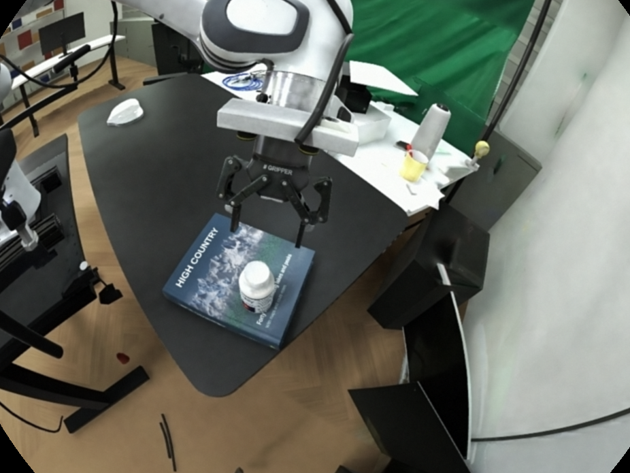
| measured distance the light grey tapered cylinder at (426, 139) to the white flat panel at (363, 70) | 37.1 cm |
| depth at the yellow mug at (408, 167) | 83.3 cm |
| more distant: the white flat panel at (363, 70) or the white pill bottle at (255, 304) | the white flat panel |
